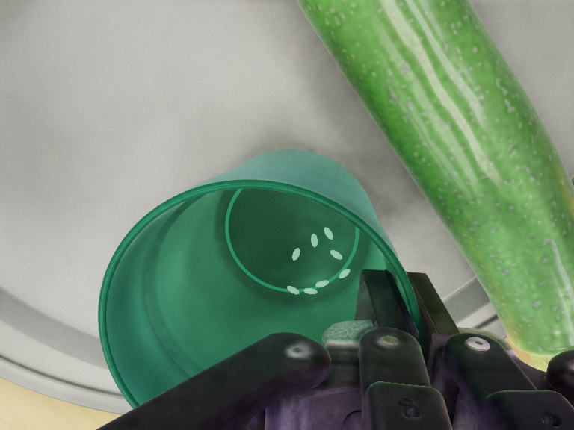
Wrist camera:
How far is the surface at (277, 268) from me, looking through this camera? 22.8 centimeters
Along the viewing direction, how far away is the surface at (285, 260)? 22.7 centimeters
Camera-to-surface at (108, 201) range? 23.7 centimeters
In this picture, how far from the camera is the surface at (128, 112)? 22.6 centimeters
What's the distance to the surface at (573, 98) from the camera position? 21.1 centimeters
